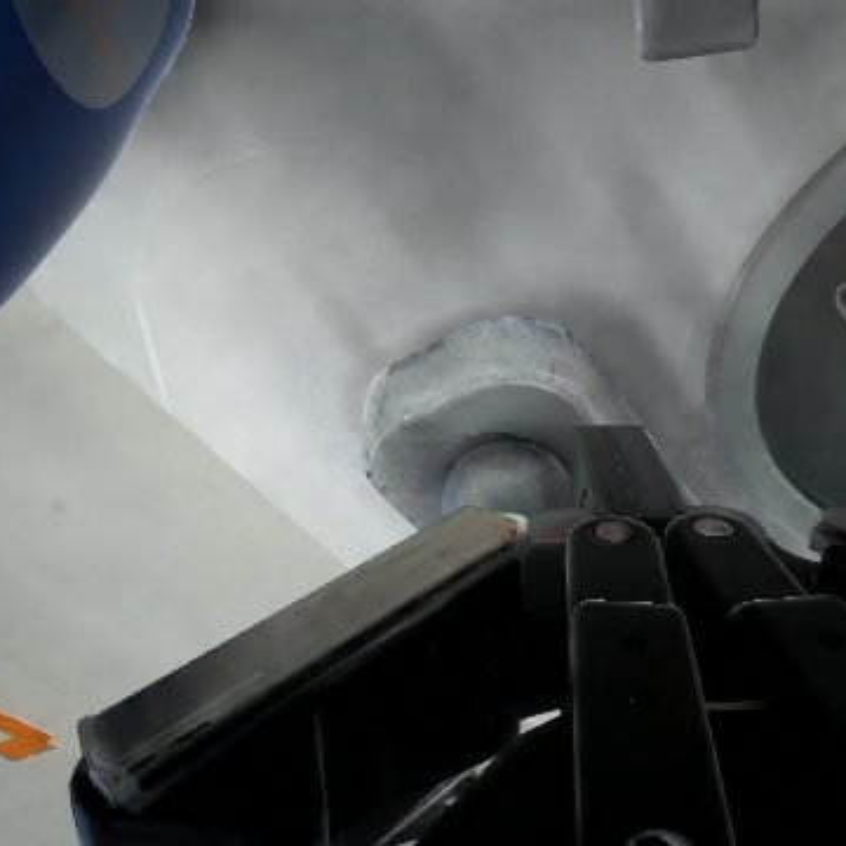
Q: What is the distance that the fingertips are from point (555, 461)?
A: ~4.5 centimeters.
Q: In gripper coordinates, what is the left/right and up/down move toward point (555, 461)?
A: Left: 0.2 centimeters, down: 1.7 centimeters.
